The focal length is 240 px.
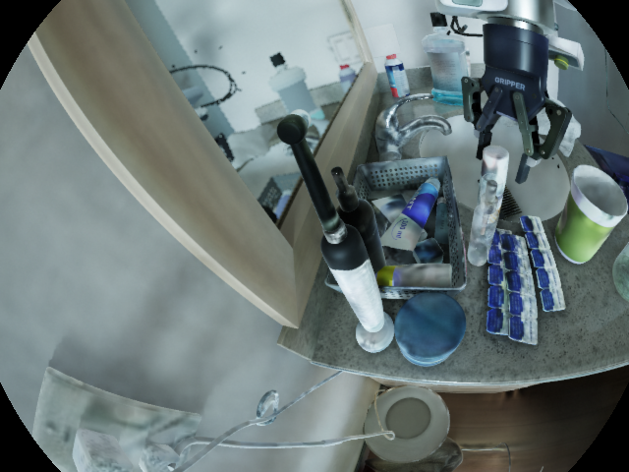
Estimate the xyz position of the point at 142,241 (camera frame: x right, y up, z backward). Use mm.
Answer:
(-97, -3, -110)

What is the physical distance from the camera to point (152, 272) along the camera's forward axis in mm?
116

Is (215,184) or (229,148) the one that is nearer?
(215,184)

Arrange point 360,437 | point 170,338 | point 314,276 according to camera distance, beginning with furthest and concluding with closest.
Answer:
1. point 360,437
2. point 314,276
3. point 170,338

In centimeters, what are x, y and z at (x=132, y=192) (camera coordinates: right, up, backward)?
(-9.9, 2.4, -10.1)

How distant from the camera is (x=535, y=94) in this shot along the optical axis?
13.0 cm

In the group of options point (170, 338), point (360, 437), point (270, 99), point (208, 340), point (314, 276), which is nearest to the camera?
point (170, 338)

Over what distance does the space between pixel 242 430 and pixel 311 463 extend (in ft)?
0.820

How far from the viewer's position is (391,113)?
1.315ft

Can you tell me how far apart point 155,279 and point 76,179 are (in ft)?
0.240

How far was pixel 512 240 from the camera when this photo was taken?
0.784 feet

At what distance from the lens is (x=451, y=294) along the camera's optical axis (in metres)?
0.229

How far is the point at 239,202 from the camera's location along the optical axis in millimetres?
156

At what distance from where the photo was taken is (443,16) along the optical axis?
0.351m

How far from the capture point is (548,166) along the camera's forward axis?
0.347m

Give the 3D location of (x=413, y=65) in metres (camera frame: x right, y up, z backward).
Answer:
(0.345, 0.596, -0.636)

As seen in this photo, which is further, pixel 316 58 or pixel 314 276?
pixel 316 58

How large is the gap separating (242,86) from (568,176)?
1.874ft

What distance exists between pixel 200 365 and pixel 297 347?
0.123 meters

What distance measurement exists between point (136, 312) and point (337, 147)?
297 millimetres

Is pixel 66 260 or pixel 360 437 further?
pixel 360 437

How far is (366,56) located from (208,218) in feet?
2.465

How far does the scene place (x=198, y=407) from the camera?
13.0 cm
